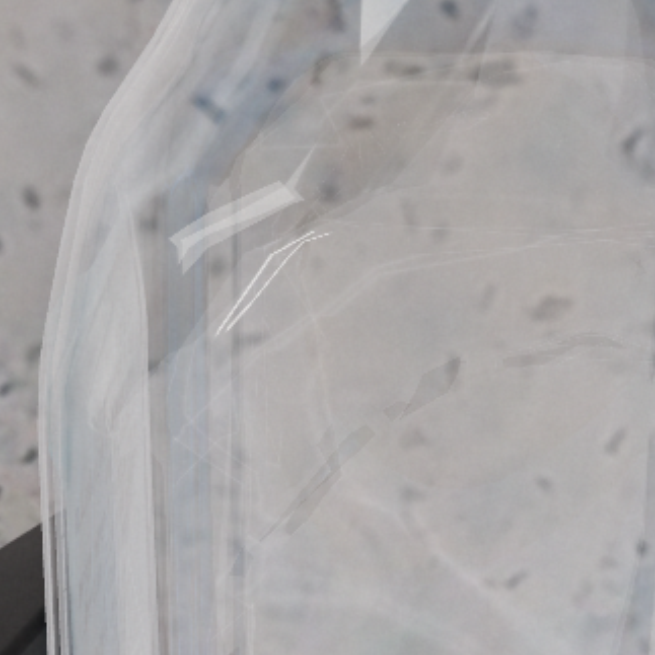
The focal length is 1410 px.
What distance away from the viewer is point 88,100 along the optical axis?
0.144 m

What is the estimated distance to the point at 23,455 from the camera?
0.158m

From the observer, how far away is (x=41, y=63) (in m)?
0.143

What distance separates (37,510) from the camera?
16.1 centimetres

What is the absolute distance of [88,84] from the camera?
14.4 centimetres

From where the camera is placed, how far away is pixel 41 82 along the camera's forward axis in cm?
14.3

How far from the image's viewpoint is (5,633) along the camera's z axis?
80 mm

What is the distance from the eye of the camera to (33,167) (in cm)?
14.7

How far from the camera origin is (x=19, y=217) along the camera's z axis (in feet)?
0.488
